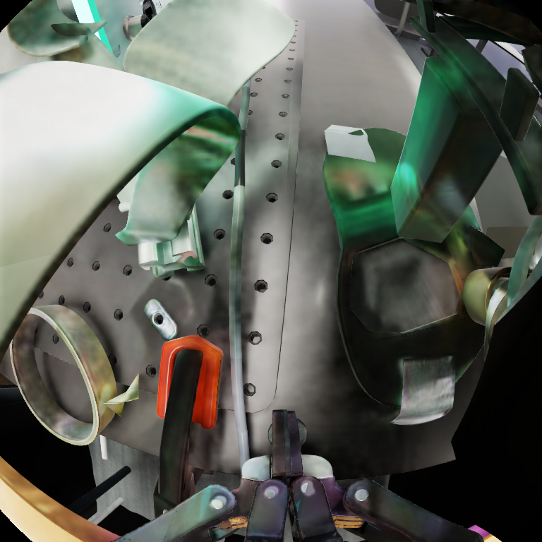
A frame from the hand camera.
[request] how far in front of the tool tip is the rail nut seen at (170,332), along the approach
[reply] 1.8 cm forward.
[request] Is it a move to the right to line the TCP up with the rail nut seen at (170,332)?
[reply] nope
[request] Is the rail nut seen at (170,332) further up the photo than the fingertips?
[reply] Yep.
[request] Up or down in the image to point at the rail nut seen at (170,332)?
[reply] Up, in its own frame.
